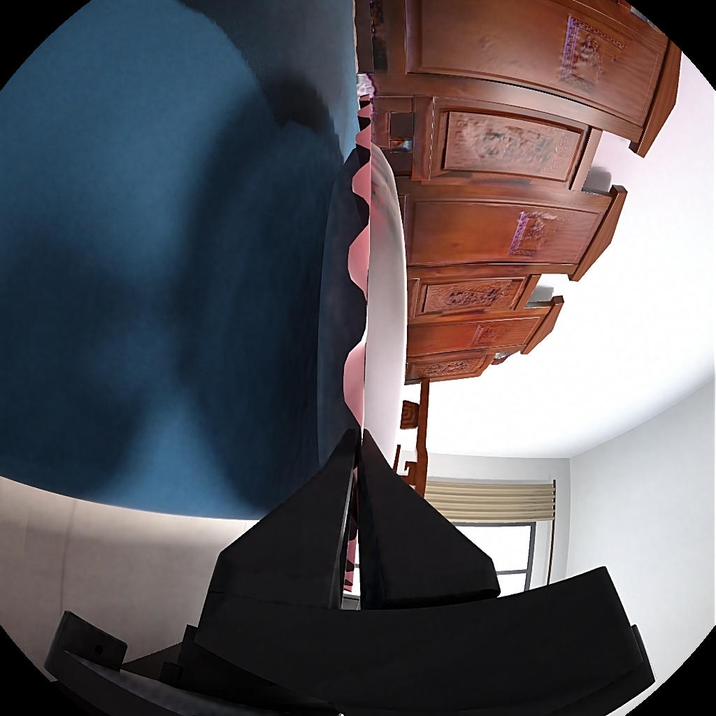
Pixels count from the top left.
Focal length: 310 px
Operator: From the camera, how far is pixel (384, 333) in millimetres? Number only.
Robot: 122
Operator: Depth to pixel (527, 309), please. (in millimetres) Number only.
Robot: 905
Operator: What depth does the camera see pixel (492, 68) at in millimetres? Number only.
Robot: 304
Operator: Depth reading at pixel (333, 459) in millimetres? Number only.
Robot: 83
